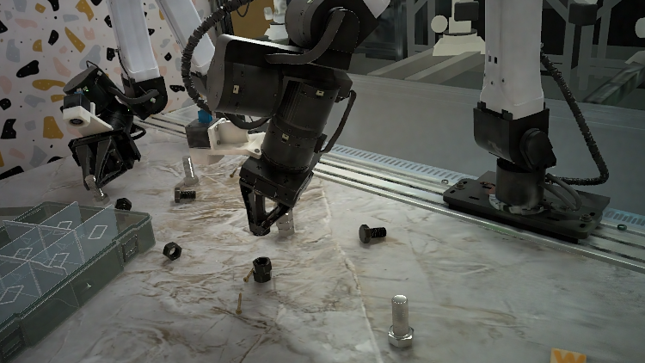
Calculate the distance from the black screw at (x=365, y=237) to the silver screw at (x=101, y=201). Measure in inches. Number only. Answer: 17.1
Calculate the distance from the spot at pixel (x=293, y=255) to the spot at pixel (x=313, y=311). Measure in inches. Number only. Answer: 4.8
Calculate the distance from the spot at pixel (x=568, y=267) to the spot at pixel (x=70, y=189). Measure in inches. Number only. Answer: 32.0
